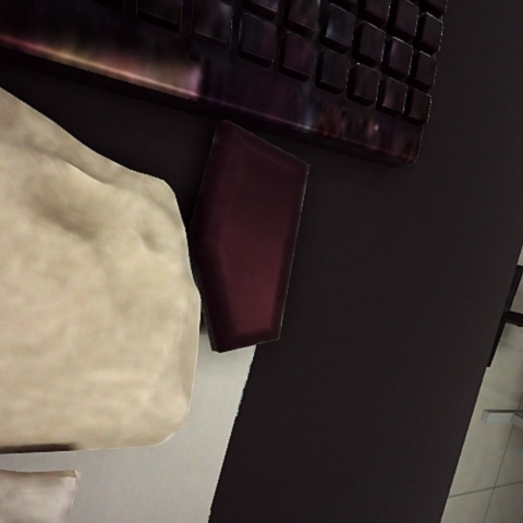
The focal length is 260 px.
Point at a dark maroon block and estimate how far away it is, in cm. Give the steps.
Position in the image: (247, 194)
Opposite edges: (222, 352), (259, 137)
Size in the image = sqrt((259 - 222)**2 + (352 - 137)**2) = 218 px
Physical size ~ 9.4 cm
Depth = focal length * physical size / size in the image = 260 * 9.4 / 218 = 11.2 cm
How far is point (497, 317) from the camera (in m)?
0.244
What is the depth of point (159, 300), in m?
0.067
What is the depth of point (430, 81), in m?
0.145
